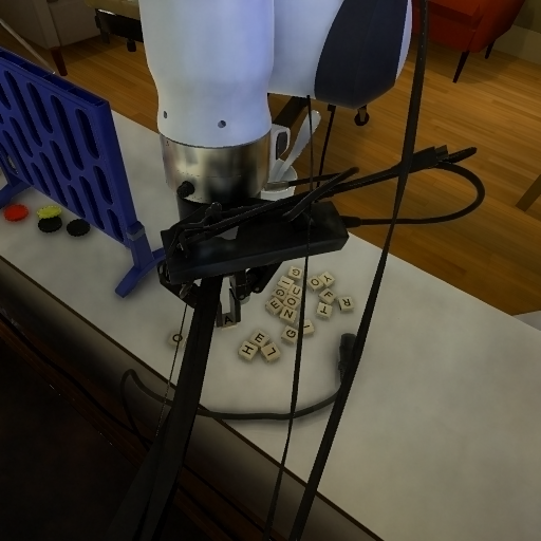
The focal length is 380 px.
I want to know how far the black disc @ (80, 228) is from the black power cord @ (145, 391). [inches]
Approximately 10.8 in
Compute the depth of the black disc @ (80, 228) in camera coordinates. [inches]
Approximately 22.4 in
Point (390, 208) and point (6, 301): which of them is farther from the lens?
Point (390, 208)
